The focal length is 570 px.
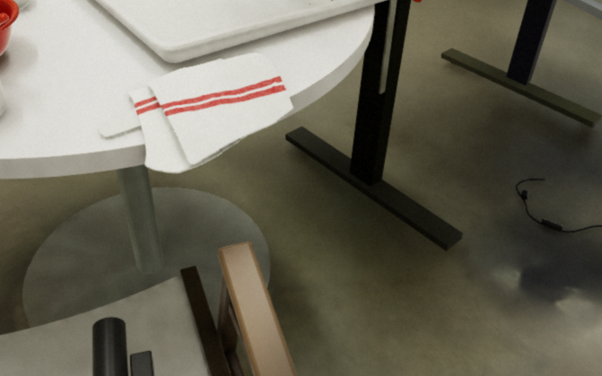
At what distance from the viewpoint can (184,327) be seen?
2.570 feet

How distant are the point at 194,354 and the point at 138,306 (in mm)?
118

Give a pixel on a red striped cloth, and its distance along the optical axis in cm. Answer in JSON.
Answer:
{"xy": [222, 94], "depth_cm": 64.6}

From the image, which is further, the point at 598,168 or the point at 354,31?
the point at 598,168

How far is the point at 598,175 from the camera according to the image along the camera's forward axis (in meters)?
1.743

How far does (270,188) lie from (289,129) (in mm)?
299

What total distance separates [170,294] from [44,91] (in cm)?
32.7

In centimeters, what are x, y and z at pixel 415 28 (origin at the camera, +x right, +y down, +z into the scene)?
(50.6, -70.4, 248.5)

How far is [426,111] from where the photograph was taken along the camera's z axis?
197.8cm

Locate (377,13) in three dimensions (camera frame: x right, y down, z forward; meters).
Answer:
(0.172, -0.394, 1.274)

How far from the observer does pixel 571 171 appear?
175.1 centimetres

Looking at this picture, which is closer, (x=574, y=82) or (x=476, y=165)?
(x=476, y=165)

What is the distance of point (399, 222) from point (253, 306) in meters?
1.009

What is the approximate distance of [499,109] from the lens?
200.9 centimetres

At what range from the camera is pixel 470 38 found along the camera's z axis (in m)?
2.432

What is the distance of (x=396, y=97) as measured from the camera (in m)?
2.042

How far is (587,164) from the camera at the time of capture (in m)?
1.782

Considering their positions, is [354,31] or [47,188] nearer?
[354,31]
